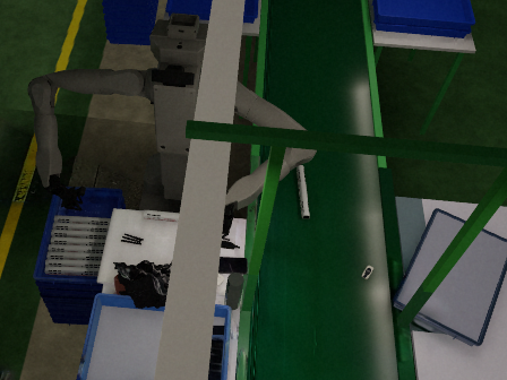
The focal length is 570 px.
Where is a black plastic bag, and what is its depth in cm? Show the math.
Pixel: (142, 286)
Endpoints: (142, 261), (142, 308)
Span in the image = 308 − 261 = 47 px
True span ≈ 19.0 cm
Depth = focal length × true span / span in the image = 570 × 19.0 / 47 = 230.4 cm
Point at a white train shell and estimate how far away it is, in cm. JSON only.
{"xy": [79, 270], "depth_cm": 277.2}
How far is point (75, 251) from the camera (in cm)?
285.6
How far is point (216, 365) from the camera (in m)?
2.233
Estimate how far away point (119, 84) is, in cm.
254.2
